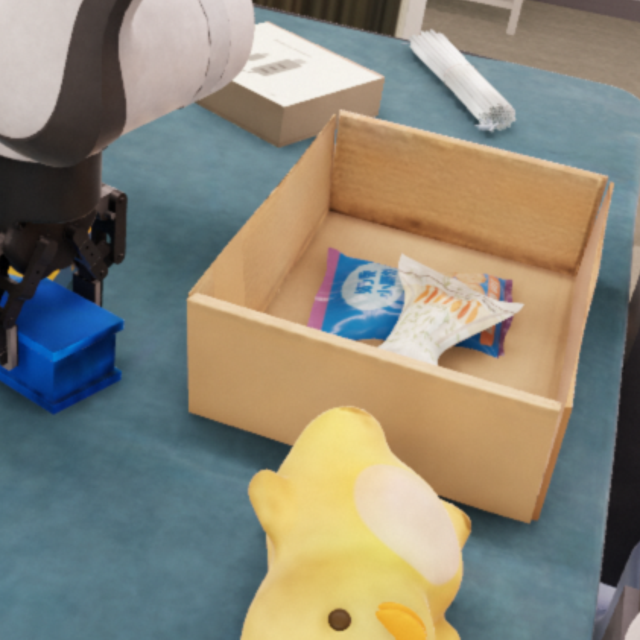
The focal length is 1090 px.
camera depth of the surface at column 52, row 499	70.5 centimeters
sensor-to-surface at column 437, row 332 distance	85.6 centimeters
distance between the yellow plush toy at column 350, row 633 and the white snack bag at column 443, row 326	39.2 centimeters
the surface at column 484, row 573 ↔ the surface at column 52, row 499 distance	28.3 centimeters
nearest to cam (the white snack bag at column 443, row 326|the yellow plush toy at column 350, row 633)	the yellow plush toy
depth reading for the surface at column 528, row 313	96.9 centimeters
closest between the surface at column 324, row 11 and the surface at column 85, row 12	the surface at column 85, row 12
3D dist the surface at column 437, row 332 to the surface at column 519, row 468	16.2 centimeters
